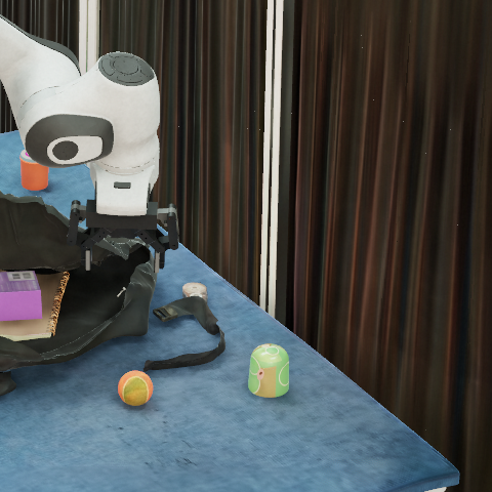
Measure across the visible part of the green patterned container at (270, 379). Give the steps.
Real size ≈ 5.4 cm
Edges: (249, 378), (288, 381)
Apparent size = √((288 − 249)² + (381 − 378)²) = 39 px
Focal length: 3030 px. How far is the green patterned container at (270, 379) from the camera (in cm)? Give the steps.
Depth = focal length × real size / apparent size = 3030 × 5.4 / 39 = 419.5 cm
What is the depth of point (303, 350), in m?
4.211
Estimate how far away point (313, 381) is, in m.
4.135
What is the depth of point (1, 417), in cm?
403.7
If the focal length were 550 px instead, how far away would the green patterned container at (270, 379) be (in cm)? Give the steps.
Depth = focal length × real size / apparent size = 550 × 5.4 / 39 = 76.2 cm
